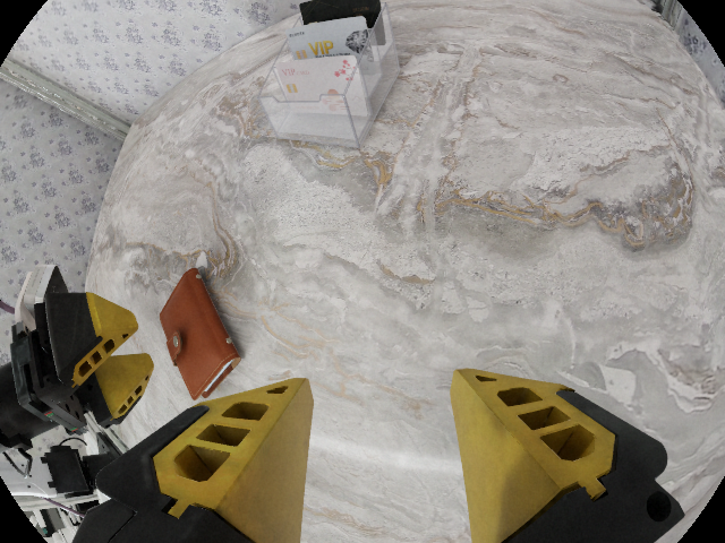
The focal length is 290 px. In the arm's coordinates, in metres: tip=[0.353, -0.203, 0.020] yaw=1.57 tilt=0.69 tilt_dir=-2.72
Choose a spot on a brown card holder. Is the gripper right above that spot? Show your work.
Brown card holder: pixel (186, 313)
Going straight down, the gripper lands at: (424, 360)
Offset right in the picture ≈ -0.204 m
Offset up in the picture ≈ 0.034 m
Picture right, in the arm's axes = (cos(yaw), sin(yaw)) = (cos(1.57), sin(1.57)) = (0.001, 1.000)
Picture up, in the arm's axes = (-sin(yaw), cos(yaw)) = (-1.000, 0.001)
Move = offset right × picture right + offset up × picture up = -0.204 × (0.001, 1.000) + 0.034 × (-1.000, 0.001) = (-0.034, -0.204) m
Goal = tip + move = (0.353, -0.203) + (-0.034, -0.204) = (0.319, -0.407) m
Length of the move = √((-0.034)² + (-0.204)²) = 0.207 m
Lined up (within 0.02 m)? 0.207 ≥ 0.02, so no
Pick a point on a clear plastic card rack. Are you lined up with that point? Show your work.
Clear plastic card rack: pixel (372, 78)
Going straight down, the gripper lands at: (424, 360)
Offset right in the picture ≈ -0.013 m
Offset up in the picture ≈ 0.203 m
Picture right, in the arm's axes = (cos(yaw), sin(yaw)) = (cos(1.57), sin(1.57)) = (0.001, 1.000)
Picture up, in the arm's axes = (-sin(yaw), cos(yaw)) = (-1.000, 0.001)
Move = offset right × picture right + offset up × picture up = -0.013 × (0.001, 1.000) + 0.203 × (-1.000, 0.001) = (-0.203, -0.013) m
Goal = tip + move = (0.353, -0.203) + (-0.203, -0.013) = (0.150, -0.216) m
Length of the move = √((-0.203)² + (-0.013)²) = 0.203 m
Lined up (within 0.02 m)? 0.203 ≥ 0.02, so no
